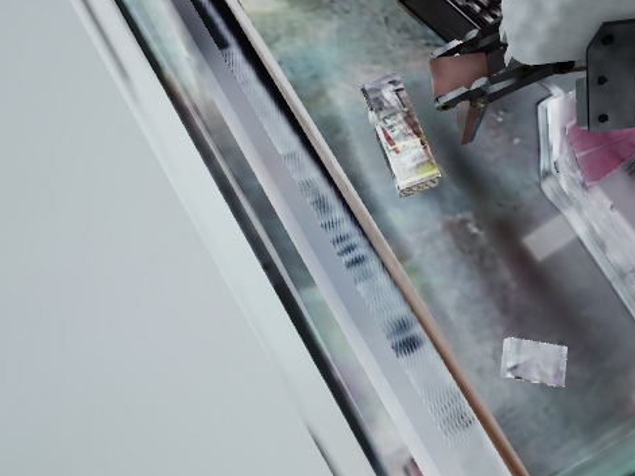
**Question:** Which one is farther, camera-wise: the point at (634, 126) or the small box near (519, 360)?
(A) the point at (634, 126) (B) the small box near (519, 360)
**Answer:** B

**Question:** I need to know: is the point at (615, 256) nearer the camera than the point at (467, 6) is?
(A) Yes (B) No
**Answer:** A

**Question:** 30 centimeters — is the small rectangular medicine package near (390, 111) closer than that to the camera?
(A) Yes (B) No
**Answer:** B

